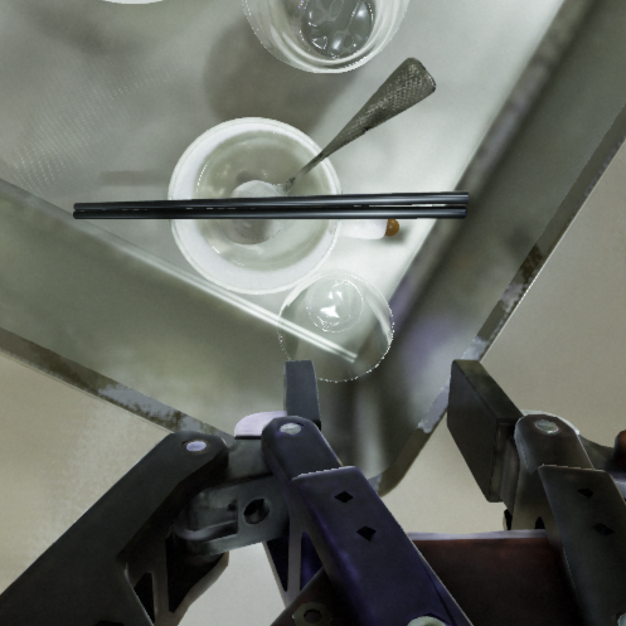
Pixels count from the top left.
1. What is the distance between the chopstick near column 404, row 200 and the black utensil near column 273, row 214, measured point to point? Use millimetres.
80 mm or so.
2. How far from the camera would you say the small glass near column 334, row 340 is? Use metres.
Looks like 0.443 m.
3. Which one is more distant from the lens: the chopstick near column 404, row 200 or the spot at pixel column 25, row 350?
The chopstick near column 404, row 200 is farther.
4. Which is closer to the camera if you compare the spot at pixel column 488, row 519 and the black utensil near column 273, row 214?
I'd say the spot at pixel column 488, row 519.
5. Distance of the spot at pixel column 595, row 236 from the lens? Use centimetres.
About 25.7 cm.
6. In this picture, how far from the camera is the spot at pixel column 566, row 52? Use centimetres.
Looks like 37.6 cm.
